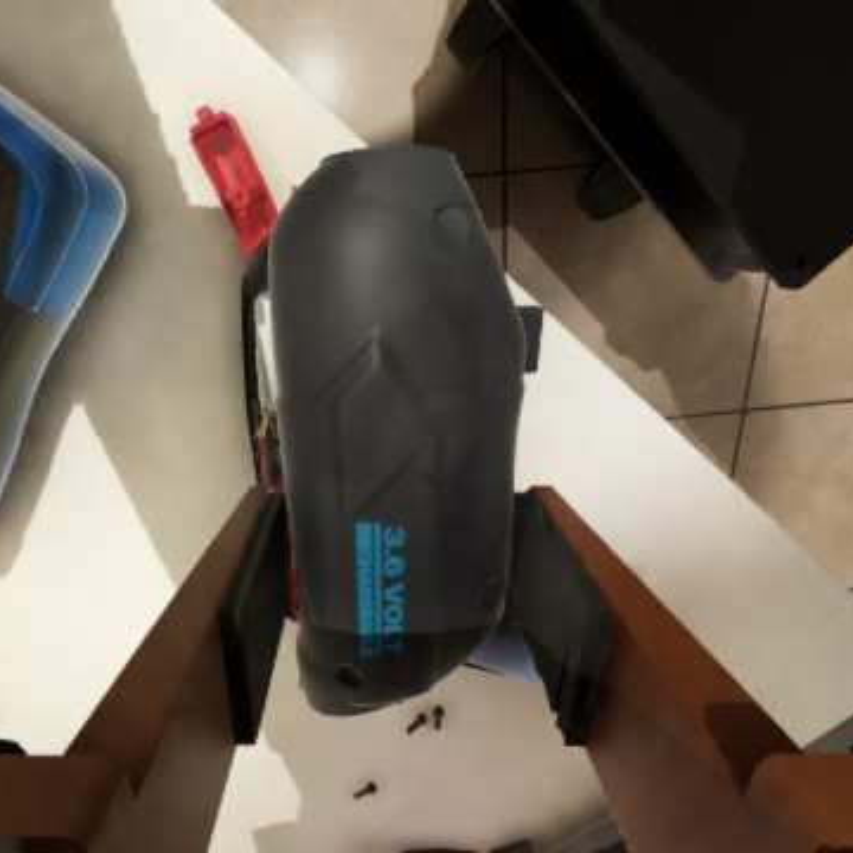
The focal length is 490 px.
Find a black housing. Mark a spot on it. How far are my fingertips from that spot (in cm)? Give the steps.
Where the fingertips would meet: at (400, 545), depth ≈ 10.3 cm
Black housing: at (368, 233), depth ≈ 6.9 cm
Forward = object depth - fingertip depth = 6.9 - 10.3 = -3.4 cm
Right of the fingertips ≈ -0.6 cm
Down from the fingertips ≈ -5.2 cm
Straight-line distance = sqrt(forward^2 + right^2 + down^2) = sqrt((-3.4)^2 + (-0.6)^2 + (-5.2)^2) = 6.2 cm
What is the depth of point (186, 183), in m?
0.14
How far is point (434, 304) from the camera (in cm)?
7.1
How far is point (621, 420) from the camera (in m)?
0.16
